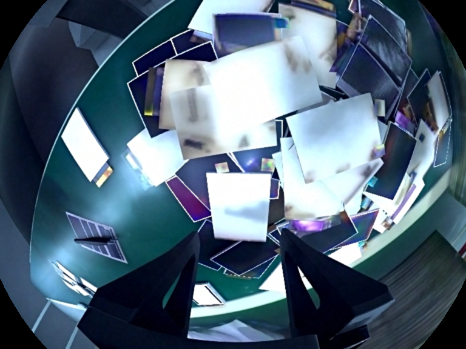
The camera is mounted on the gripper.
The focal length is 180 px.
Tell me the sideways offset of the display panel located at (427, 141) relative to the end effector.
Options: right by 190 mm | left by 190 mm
right by 190 mm
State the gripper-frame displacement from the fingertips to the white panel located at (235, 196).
Left by 3 mm, up by 17 mm, forward by 25 mm.
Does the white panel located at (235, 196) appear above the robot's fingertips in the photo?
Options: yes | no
yes
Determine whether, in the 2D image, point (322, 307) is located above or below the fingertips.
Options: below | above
below
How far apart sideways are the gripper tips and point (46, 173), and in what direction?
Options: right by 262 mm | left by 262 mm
left by 262 mm
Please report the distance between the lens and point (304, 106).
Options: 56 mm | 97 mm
97 mm
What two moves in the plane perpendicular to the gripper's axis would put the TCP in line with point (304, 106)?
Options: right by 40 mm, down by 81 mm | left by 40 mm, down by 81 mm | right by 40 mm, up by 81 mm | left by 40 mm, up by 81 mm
right by 40 mm, up by 81 mm
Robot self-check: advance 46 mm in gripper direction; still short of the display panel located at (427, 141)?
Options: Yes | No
No
